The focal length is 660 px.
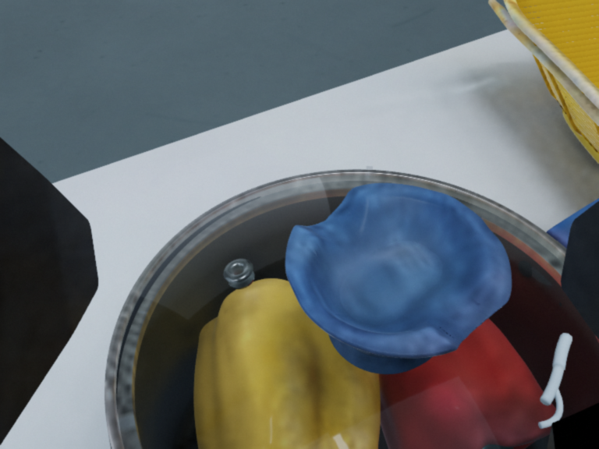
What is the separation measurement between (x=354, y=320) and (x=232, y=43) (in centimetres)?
181.1

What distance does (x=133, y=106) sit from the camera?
5.511 ft

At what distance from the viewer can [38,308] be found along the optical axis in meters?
0.082

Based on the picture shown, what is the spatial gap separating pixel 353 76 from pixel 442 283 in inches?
65.23

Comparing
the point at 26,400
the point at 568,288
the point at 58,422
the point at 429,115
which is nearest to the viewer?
the point at 26,400

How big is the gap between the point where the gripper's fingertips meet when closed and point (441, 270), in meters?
0.092

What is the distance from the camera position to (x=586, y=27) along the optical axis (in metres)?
0.429

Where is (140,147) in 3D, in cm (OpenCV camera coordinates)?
(-37.9, -18.3, 157.0)

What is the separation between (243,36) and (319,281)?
1834 millimetres

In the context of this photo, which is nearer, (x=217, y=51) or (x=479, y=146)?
(x=479, y=146)

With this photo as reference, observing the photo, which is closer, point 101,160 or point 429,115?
point 429,115

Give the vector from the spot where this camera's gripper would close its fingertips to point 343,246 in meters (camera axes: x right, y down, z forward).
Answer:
(0.008, 0.002, 0.085)

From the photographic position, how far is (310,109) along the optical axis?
448 millimetres

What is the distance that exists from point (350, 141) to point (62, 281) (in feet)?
1.141

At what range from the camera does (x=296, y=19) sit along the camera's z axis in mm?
1987

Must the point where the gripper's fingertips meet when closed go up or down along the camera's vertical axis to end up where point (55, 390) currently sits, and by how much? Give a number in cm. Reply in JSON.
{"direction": "down", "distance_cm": 7.1}

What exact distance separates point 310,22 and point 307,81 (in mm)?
306

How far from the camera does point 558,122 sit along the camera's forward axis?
0.442 metres

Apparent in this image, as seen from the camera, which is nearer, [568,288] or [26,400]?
[26,400]

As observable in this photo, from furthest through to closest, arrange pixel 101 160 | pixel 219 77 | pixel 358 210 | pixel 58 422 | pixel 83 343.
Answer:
pixel 219 77 → pixel 101 160 → pixel 83 343 → pixel 58 422 → pixel 358 210

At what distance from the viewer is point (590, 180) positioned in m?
0.403

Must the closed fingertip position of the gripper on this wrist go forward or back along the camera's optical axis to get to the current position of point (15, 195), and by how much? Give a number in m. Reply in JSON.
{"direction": "back", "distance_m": 0.028}

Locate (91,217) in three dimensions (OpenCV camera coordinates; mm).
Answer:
(-118, -4, 376)

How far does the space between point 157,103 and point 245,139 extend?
1.331m

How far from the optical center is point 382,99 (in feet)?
1.500

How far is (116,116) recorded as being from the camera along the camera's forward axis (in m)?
1.650

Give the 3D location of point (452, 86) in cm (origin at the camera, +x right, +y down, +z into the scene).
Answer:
(10.9, -9.8, 46.9)
